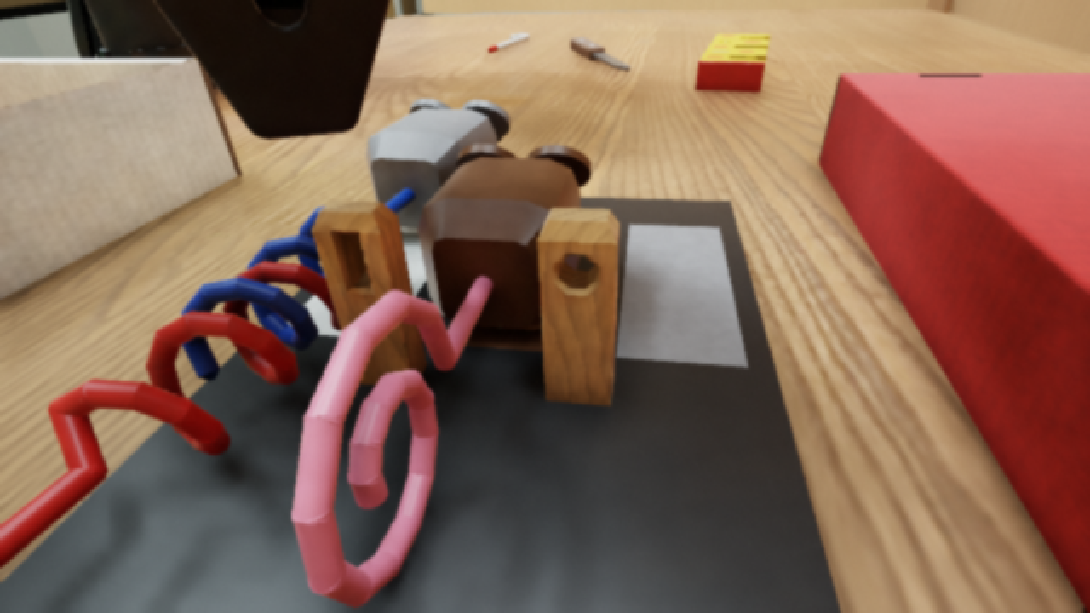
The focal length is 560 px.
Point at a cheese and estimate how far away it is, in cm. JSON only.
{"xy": [734, 72], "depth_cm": 40.9}
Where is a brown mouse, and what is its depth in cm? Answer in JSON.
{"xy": [484, 235], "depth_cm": 13.8}
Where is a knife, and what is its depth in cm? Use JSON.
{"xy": [595, 51], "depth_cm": 53.9}
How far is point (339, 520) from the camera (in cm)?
11.0
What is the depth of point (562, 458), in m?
0.12
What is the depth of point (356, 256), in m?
0.13
